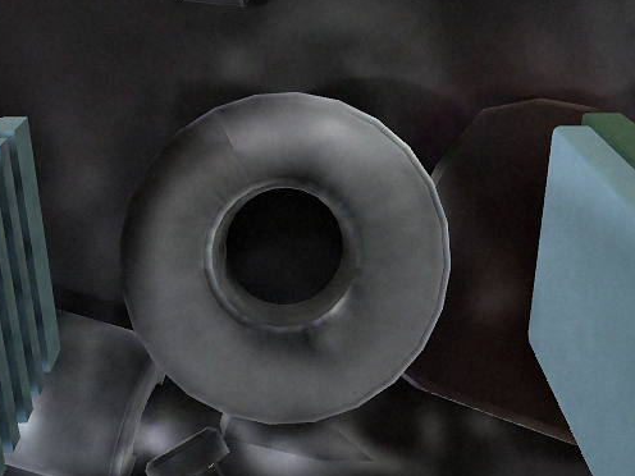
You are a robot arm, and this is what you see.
Tell me the distance between the camera and the steel spacer at <365, 329>.
(a) 2 inches
(b) 6 inches
(c) 3 inches
Answer: (c)
The point at <96, 200> is how far from the camera?
(a) 4 inches
(b) 8 inches
(c) 2 inches
Answer: (a)
How much distance lies between the point at <355, 265> and the point at <570, 257>, point to point?
(a) 2 inches
(b) 1 inch
Answer: (b)
